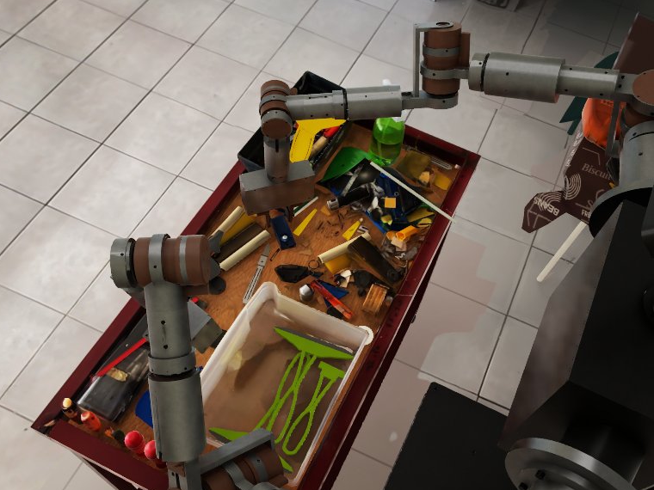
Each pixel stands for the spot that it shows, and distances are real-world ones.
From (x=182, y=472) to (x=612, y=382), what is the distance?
0.499 m

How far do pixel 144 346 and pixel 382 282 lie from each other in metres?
0.494

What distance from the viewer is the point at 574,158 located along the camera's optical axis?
5.560 ft

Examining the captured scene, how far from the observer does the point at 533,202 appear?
1715 millimetres

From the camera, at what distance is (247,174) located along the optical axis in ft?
4.115

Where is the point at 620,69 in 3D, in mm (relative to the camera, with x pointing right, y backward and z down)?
(913, -1909, -547)

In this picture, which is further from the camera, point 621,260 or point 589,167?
point 589,167

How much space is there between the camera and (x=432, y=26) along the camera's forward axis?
3.541ft

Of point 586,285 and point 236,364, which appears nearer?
point 586,285

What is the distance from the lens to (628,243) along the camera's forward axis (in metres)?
0.762

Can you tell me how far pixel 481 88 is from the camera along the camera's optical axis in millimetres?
1091

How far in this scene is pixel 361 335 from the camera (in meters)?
1.216

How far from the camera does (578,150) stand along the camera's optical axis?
1.713m

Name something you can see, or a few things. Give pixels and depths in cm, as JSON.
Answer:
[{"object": "wide green squeegee", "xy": [311, 347], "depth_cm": 122.9}, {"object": "translucent plastic bin", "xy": [260, 370], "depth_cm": 121.3}]

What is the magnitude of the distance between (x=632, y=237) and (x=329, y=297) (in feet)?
2.178

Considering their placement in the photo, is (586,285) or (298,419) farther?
(298,419)

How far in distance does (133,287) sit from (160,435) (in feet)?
0.564

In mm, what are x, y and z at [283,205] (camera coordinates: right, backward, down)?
(-90, -1311, -83)
